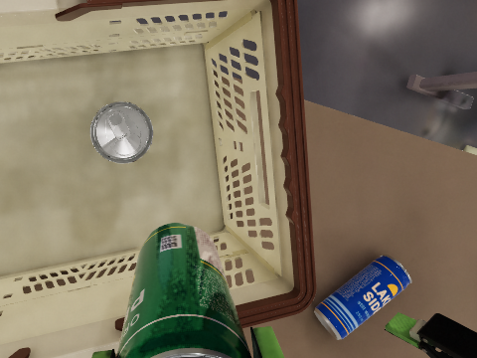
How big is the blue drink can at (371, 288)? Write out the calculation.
Physical span ≈ 14.1 cm
Edges: (324, 327), (401, 265)
Span in the image = √((401 - 324)² + (327 - 265)²) = 99 px
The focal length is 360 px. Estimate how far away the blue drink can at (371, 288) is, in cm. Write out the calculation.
Depth = focal length × physical span / span in the image = 360 × 14.1 / 99 = 51.3 cm
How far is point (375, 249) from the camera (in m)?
0.553
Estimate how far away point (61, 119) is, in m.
0.417
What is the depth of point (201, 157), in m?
0.462
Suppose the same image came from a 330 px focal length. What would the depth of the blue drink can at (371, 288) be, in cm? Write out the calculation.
Depth = focal length × physical span / span in the image = 330 × 14.1 / 99 = 47.0 cm
